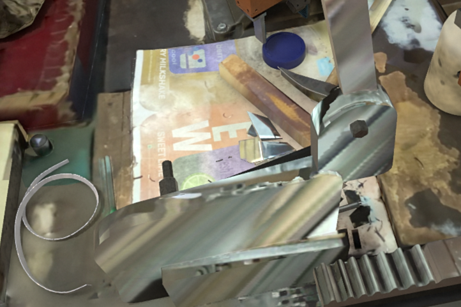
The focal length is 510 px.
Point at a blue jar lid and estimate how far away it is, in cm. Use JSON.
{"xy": [274, 52], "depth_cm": 93.7}
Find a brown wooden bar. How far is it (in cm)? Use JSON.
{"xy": [288, 112], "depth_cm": 83.5}
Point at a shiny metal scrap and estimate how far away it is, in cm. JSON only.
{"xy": [264, 131], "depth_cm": 85.0}
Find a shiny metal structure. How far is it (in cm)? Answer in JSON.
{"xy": [219, 243], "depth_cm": 59.4}
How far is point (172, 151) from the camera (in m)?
0.849
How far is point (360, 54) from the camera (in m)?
0.412
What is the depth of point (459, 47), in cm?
71.3
